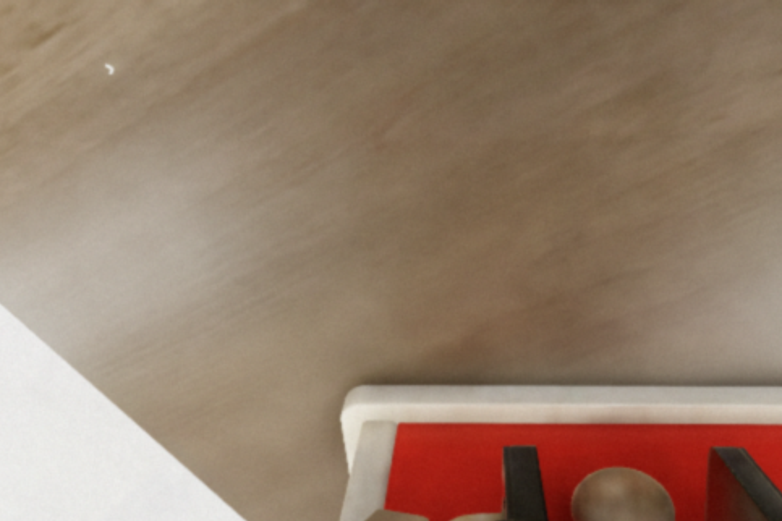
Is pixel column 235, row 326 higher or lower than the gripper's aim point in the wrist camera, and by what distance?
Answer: 24 mm up in the wrist view.
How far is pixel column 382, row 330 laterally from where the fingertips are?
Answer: About 60 mm to the left, I think.
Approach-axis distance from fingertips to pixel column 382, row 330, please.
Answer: About 47 mm, forward only.
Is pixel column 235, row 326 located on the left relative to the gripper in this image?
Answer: yes
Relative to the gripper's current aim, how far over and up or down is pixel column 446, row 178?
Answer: Approximately 40 mm to the left and 66 mm up.
